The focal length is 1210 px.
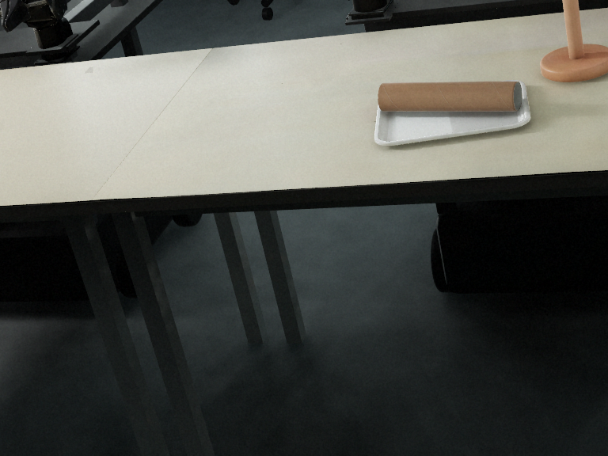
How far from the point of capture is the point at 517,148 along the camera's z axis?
1942 millimetres

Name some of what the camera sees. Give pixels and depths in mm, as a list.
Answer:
- wooden paper towel holder (597, 58): 2140 mm
- brown empty cardboard tube (414, 100): 2104 mm

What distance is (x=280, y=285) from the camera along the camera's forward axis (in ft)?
9.452

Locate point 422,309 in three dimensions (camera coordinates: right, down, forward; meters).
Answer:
(0.290, 0.199, 2.980)

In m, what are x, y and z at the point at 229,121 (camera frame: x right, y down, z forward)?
(-0.140, -0.201, 2.290)

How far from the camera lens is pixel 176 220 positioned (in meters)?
3.565

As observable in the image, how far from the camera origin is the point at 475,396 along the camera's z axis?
8.643ft

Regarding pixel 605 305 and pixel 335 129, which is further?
pixel 605 305

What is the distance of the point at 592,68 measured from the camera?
210.9 cm

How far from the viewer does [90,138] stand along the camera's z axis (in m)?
2.362

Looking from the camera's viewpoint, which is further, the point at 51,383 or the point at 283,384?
the point at 51,383

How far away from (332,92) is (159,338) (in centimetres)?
57.0

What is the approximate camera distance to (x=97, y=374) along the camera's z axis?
9.903 feet

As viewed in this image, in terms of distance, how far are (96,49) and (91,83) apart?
413 millimetres

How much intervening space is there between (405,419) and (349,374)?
23.0 cm

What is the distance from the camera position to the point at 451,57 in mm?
2346

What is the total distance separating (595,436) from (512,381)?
26.3 cm
